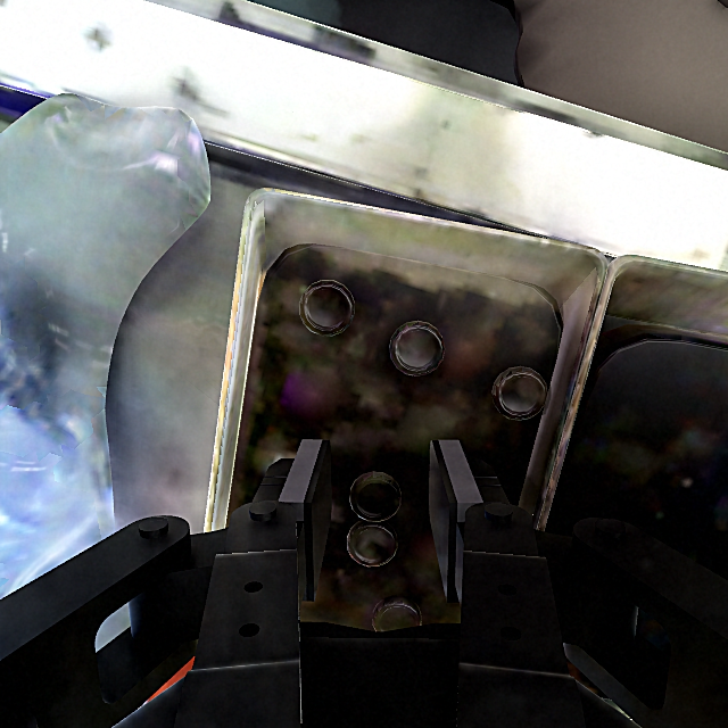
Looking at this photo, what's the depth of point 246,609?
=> about 8.1 cm
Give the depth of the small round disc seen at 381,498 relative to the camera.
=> about 16.9 cm
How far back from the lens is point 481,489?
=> about 13.6 cm
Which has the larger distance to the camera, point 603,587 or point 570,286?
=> point 570,286
